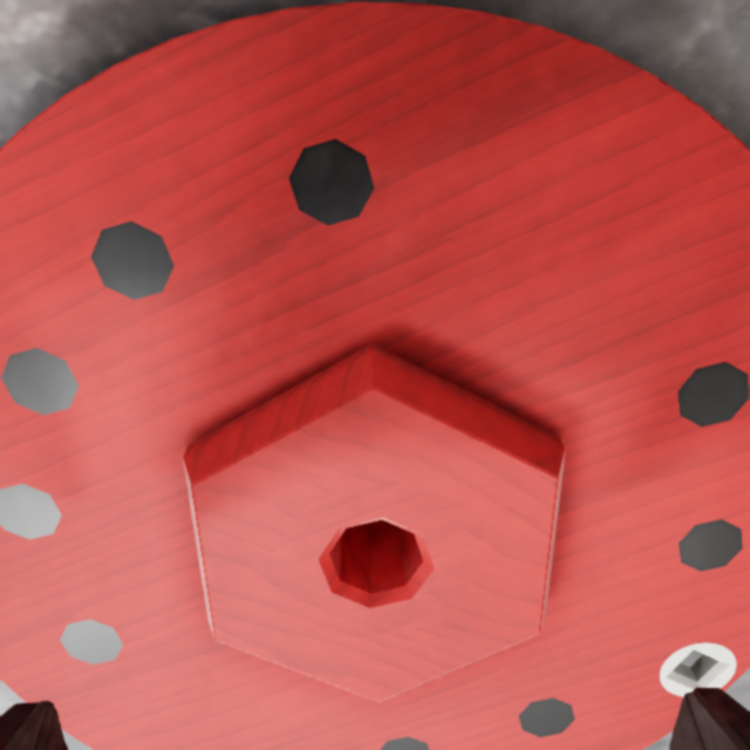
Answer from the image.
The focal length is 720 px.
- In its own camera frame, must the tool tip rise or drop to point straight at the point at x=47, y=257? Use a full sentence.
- In the wrist camera frame, the gripper points at the point at x=47, y=257 by going up.
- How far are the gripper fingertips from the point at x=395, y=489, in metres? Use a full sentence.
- The straight-line distance between the gripper tips and the point at x=395, y=489 is 0.035m.
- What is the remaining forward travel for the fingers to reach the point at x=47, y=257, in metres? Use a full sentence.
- The remaining forward travel before the fingers are even with the point at x=47, y=257 is 0.037m.
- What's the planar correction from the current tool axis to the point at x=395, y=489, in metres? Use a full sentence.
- Aligning the claw with the point at x=395, y=489 in the gripper frame takes 0.004m to the right and 0.021m up.
